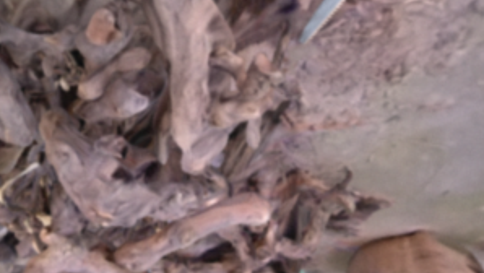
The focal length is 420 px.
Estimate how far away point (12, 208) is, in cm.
57.0
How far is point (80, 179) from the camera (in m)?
0.46
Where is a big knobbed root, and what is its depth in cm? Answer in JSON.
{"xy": [59, 268], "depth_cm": 55.9}
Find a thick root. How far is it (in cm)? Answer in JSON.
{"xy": [135, 260], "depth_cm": 53.8}
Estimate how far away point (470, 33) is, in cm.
69.4
